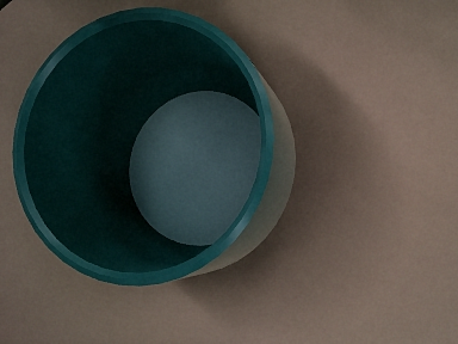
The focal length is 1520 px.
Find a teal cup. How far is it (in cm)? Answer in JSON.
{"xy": [132, 91], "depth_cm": 39.0}
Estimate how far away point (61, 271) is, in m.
0.40
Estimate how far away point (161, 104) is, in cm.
39.6
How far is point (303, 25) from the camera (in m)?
0.39
